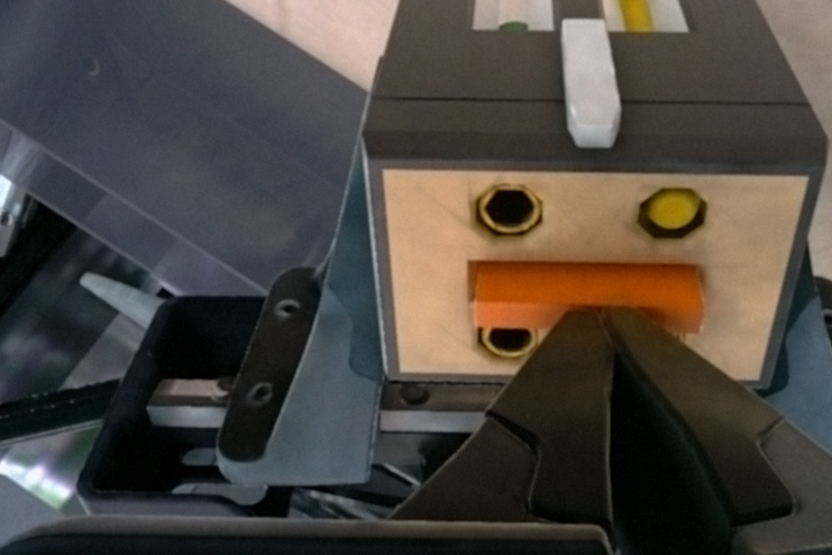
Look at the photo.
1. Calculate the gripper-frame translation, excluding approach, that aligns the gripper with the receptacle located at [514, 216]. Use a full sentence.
Lining the jaws up with the receptacle located at [514, 216] requires a translation of 0.011 m to the left and 0.016 m up.
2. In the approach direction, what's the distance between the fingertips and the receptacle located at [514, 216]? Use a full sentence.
The along-axis distance from the fingertips to the receptacle located at [514, 216] works out to 0.007 m.
